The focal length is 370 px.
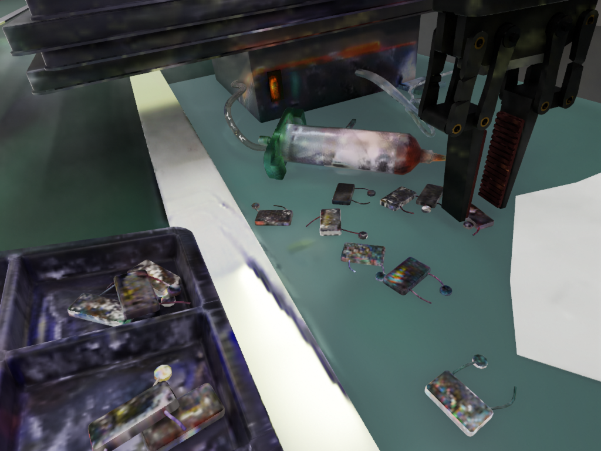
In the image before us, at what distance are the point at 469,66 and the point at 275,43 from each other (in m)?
0.24

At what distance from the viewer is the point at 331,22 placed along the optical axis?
0.40 meters

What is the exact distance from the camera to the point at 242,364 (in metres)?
0.15

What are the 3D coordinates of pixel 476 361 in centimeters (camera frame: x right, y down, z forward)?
(9.3, 7.2, 19.3)

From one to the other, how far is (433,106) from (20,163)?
497 mm

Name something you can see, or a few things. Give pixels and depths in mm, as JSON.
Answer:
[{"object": "glue syringe", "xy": [369, 149], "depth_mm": 337}]

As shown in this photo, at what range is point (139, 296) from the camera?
0.616ft

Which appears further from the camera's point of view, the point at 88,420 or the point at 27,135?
the point at 27,135

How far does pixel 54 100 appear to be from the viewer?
0.68 m

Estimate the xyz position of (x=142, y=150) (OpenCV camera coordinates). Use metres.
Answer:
(-0.198, -0.094, 0.459)

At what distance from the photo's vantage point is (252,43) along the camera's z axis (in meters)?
0.37

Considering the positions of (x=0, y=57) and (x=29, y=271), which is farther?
(x=0, y=57)

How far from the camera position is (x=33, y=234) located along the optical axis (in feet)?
1.09

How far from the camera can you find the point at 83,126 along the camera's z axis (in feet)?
1.81

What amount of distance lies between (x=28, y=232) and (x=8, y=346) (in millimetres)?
234

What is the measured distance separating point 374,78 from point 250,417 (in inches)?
18.30

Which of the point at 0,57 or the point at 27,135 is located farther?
the point at 0,57

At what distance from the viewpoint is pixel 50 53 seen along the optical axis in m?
0.29
